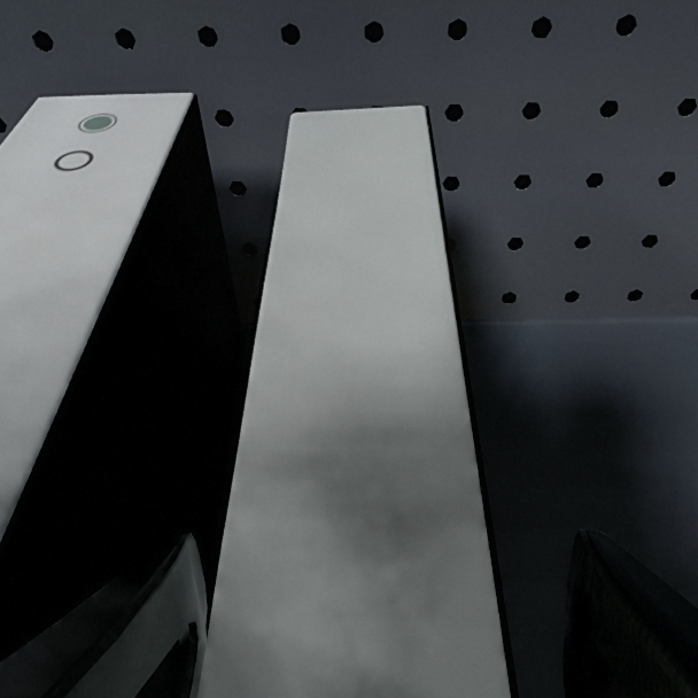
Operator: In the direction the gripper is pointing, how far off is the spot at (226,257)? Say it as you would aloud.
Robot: one hundred thirty-three millimetres
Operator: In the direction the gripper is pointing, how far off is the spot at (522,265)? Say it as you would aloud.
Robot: one hundred eighty-four millimetres
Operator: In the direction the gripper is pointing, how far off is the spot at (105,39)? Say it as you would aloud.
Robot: one hundred sixty-four millimetres
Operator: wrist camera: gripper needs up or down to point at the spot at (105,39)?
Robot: up
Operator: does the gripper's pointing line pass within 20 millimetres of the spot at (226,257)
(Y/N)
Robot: N
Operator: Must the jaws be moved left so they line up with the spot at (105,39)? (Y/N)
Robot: Y
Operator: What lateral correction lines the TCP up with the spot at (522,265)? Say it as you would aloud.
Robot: right fifty-four millimetres
